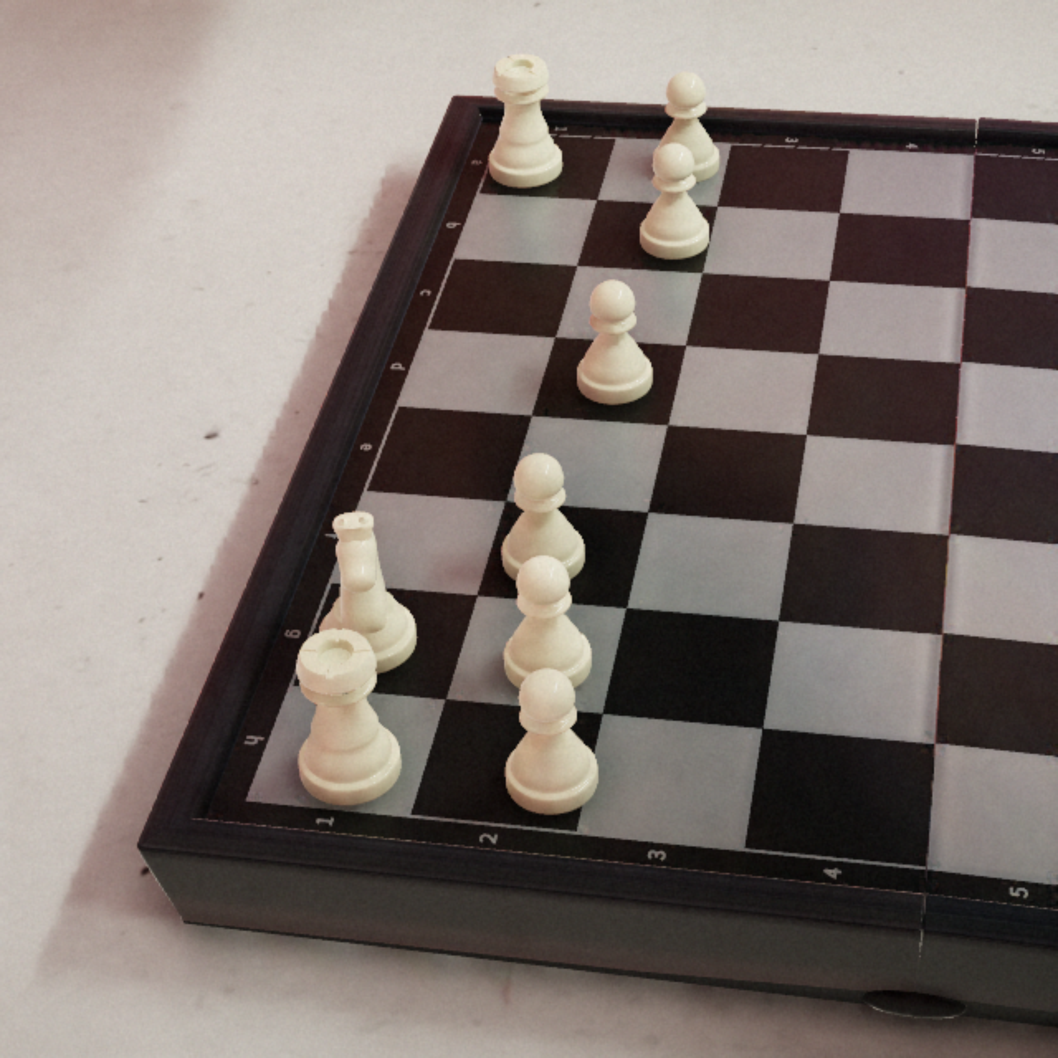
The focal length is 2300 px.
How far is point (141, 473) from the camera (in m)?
0.478
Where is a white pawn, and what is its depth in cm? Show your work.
Pixel: (614, 356)
Edges: (614, 281), (614, 405)
Span in the image = 405 − 281 = 124 px
Actual span ≈ 2.5 cm
Depth = focal length × actual span ÷ span in the image = 2300 × 2.5 ÷ 124 = 46.4 cm
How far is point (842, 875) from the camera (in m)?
0.357
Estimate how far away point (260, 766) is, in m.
0.382
